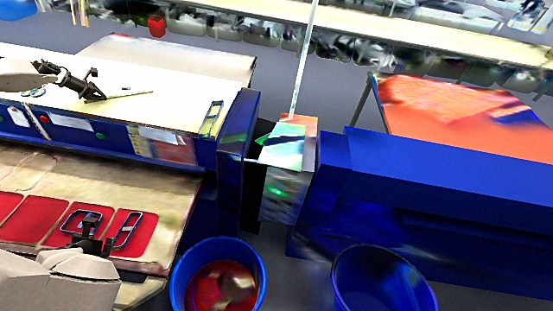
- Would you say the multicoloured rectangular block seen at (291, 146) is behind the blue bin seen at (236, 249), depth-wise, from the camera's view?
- no
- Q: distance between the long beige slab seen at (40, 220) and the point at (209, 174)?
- about 2.5 ft
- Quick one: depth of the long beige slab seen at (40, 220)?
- about 3.6 ft
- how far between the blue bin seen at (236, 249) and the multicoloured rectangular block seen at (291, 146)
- about 2.7 ft
